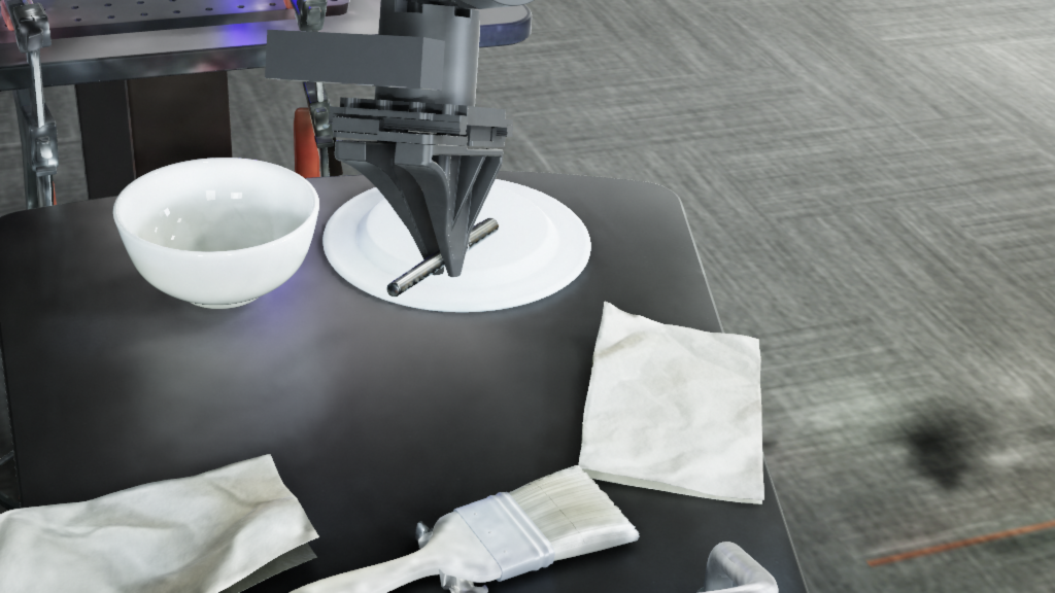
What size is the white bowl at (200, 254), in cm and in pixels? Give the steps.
Actual size ~ 12.1 cm
Opposite edges: (119, 233), (312, 233)
Size in pixels = 312 - 119 = 193 px
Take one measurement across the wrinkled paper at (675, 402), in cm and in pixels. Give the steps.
Actual size ~ 10.7 cm
Opposite edges: (588, 389), (761, 416)
Size in pixels = sqrt((761 - 588)**2 + (416 - 389)**2) = 175 px
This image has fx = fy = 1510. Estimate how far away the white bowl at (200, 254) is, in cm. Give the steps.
Depth = focal length * actual size / size in pixels = 1510 * 12.1 / 193 = 94.7 cm
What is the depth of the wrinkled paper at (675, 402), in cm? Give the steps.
Depth = focal length * actual size / size in pixels = 1510 * 10.7 / 175 = 92.3 cm
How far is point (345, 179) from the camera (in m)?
1.163
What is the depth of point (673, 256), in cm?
108.8
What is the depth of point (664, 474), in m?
0.864
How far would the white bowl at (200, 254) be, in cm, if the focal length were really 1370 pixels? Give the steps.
Depth = focal length * actual size / size in pixels = 1370 * 12.1 / 193 = 85.9 cm
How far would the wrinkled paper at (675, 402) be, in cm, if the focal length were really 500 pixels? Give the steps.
Depth = focal length * actual size / size in pixels = 500 * 10.7 / 175 = 30.6 cm
